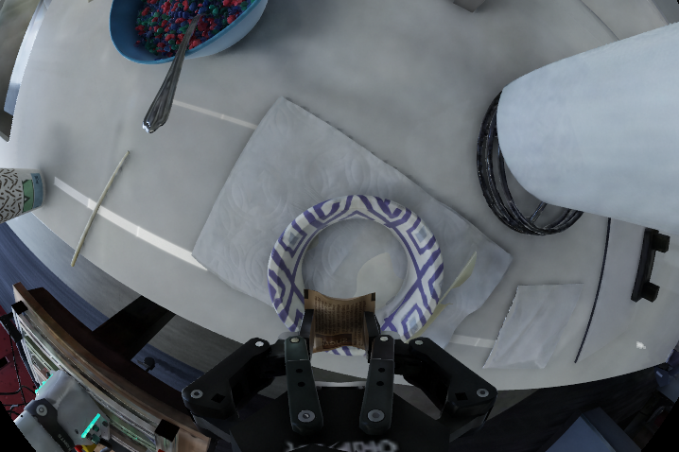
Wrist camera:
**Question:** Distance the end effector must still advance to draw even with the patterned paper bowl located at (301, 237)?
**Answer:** 4.3 cm along the approach axis.

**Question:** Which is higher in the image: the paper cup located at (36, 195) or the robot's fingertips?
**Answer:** The paper cup located at (36, 195) is higher in the image.

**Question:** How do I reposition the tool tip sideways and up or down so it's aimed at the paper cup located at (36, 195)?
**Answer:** 43.6 cm left and 8.7 cm up, then it's aligned.

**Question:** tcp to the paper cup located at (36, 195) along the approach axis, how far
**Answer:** 4.5 cm from the fingertips.

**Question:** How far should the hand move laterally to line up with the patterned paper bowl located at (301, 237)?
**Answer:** Estimate: 3.1 cm left.

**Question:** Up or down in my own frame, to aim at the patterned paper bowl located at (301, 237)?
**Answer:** I'd say up.

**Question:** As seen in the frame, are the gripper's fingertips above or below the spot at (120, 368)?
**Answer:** In the frame, the gripper's fingertips are above the spot at (120, 368).

